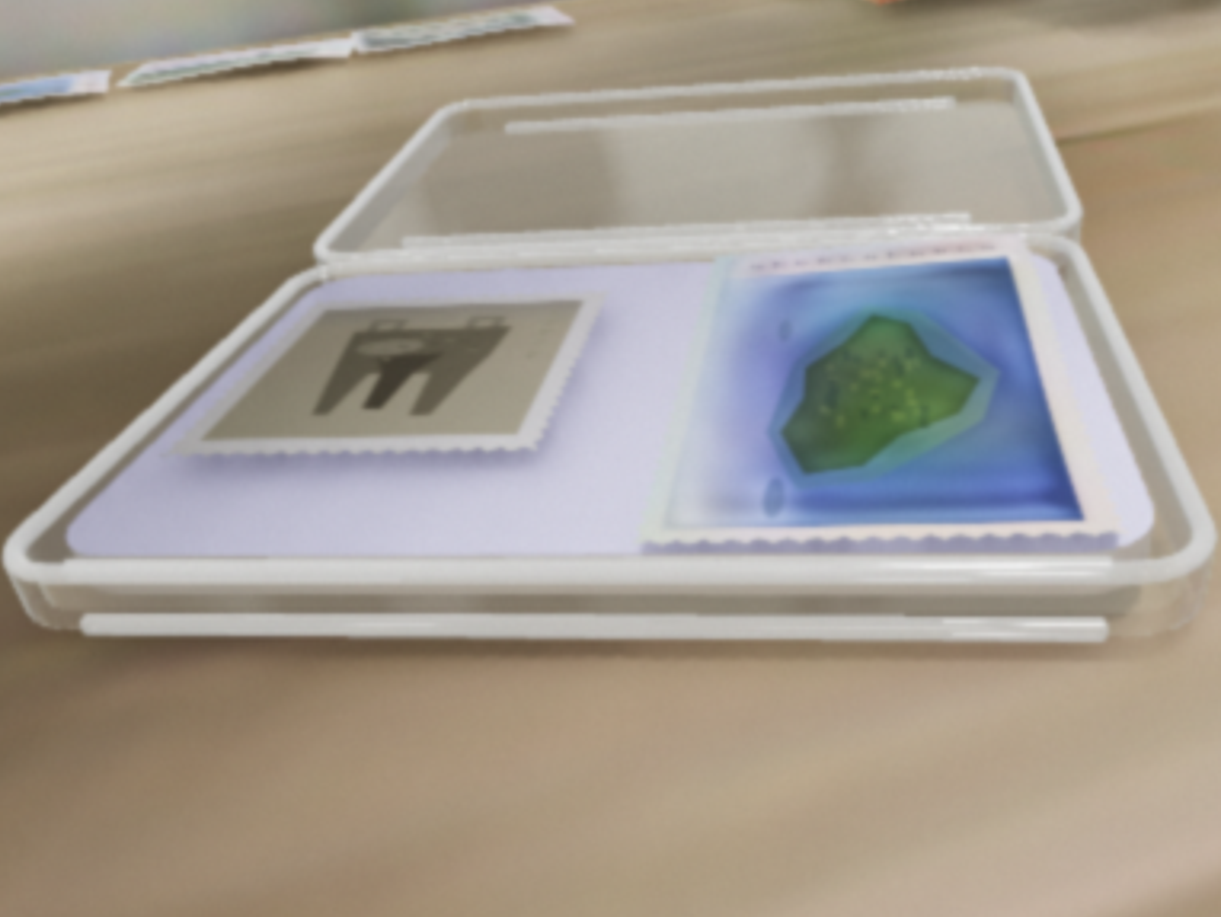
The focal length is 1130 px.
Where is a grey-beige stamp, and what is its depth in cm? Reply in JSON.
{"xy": [407, 378], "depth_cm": 9.5}
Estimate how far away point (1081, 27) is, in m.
0.22
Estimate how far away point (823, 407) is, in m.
0.09
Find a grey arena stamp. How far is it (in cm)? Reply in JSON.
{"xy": [420, 36], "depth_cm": 26.8}
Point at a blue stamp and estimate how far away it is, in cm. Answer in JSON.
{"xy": [874, 343], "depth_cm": 9.4}
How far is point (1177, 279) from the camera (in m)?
0.12
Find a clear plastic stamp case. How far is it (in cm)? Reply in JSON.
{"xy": [669, 148], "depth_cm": 15.8}
